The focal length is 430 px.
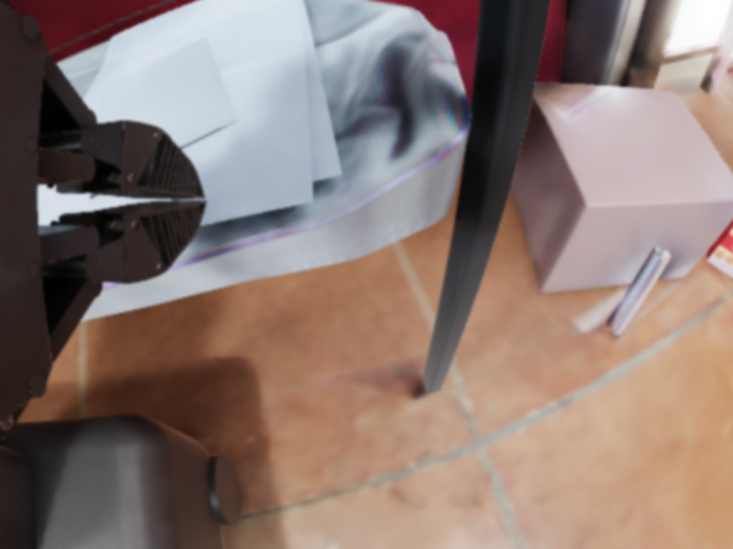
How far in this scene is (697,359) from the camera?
1.915 feet

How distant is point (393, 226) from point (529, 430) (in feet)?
1.527

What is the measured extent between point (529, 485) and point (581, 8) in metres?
0.863

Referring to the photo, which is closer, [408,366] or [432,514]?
[432,514]

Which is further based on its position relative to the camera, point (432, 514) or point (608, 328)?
point (608, 328)

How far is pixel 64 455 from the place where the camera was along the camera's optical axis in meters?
0.334

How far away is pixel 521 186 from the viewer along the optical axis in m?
0.724

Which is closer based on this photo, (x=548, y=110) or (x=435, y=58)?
(x=435, y=58)

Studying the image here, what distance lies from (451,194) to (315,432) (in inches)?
17.57

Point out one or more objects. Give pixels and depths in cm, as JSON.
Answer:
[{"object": "white paper", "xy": [243, 40], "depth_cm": 29.1}]

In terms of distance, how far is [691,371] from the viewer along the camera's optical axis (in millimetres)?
575

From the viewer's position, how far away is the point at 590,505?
495 millimetres

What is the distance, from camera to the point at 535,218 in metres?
0.673

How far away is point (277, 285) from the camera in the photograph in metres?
0.708

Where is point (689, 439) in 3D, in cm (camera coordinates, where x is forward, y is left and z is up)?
(51.9, -51.9, -26.9)

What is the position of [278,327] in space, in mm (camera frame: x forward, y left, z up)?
(669, 138, -85)

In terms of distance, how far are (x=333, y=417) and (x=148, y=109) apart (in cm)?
47.4

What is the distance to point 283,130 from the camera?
0.222 meters
